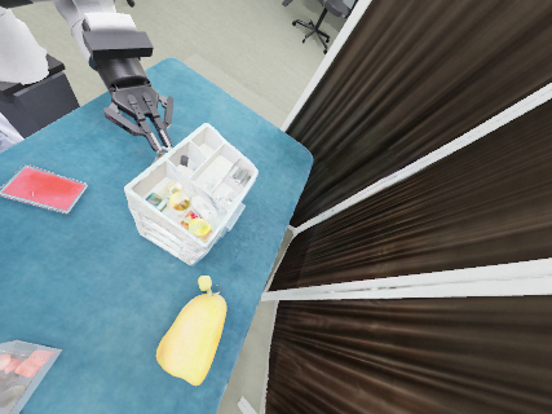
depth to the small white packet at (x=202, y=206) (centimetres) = 39
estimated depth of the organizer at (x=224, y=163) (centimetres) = 48
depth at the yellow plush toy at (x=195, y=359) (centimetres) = 39
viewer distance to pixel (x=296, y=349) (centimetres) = 79
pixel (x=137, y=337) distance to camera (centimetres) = 44
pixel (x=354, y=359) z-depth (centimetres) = 56
